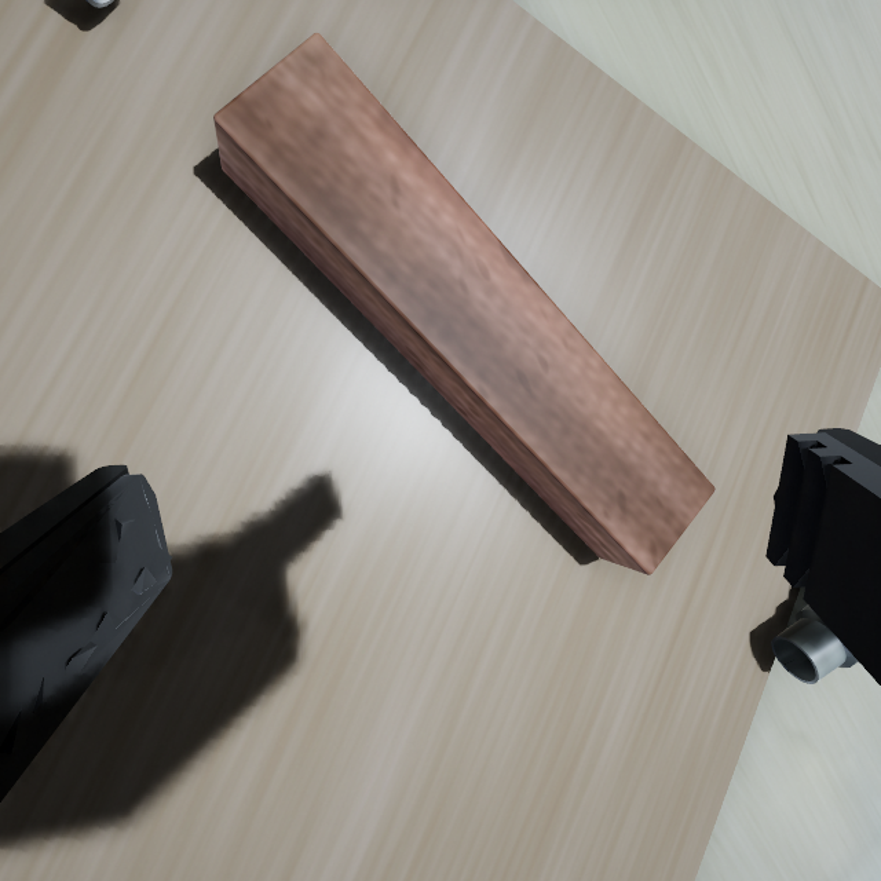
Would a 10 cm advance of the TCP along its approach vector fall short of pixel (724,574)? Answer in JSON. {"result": true}
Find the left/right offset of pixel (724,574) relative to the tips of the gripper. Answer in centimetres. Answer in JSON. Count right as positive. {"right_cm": 11.2}
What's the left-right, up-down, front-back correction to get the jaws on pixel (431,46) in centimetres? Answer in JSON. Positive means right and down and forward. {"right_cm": -1.0, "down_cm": -8.5, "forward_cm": 17.7}
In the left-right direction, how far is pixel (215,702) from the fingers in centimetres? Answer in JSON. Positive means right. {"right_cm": -7.5}
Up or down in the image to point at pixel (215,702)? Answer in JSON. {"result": "down"}
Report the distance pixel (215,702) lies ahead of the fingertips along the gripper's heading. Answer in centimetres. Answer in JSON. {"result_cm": 7.2}
